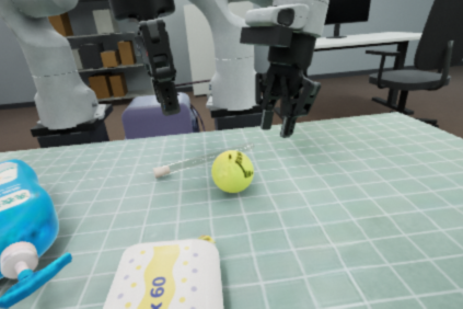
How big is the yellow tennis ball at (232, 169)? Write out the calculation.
Physical size ~ 6.4 cm
Edges: (232, 150), (232, 192)
Size in the image = 192 - 150 = 42 px
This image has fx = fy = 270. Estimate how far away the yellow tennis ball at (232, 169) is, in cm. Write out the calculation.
Distance from the camera = focal length * physical size / size in the image = 270 * 6.4 / 42 = 41.1 cm
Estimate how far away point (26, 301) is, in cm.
28.5
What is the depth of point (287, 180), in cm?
46.0
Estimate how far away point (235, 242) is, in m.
0.34
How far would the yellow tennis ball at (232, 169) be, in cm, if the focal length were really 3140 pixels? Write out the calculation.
Distance from the camera = focal length * physical size / size in the image = 3140 * 6.4 / 42 = 478.5 cm
